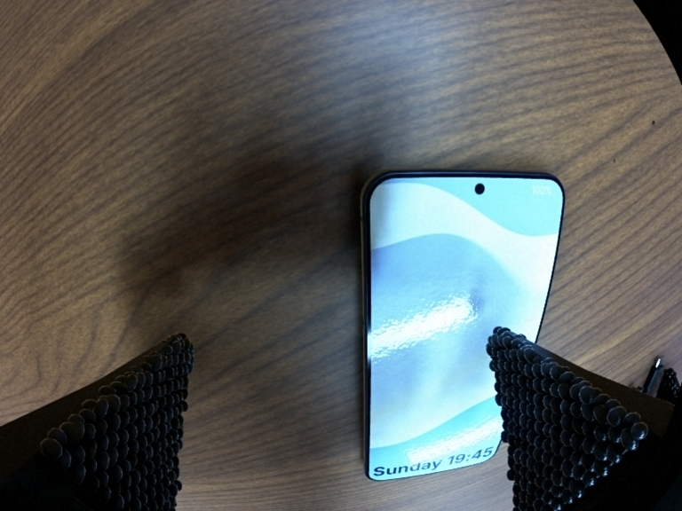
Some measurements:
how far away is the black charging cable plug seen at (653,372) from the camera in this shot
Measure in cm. 15.3 centimetres.
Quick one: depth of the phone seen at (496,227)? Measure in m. 0.103 metres.
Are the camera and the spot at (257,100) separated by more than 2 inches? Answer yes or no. Yes.
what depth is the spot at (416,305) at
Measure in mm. 112 millimetres.
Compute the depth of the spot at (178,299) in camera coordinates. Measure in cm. 11.6 centimetres.
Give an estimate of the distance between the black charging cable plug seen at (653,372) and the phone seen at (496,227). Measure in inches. 7.8 inches.
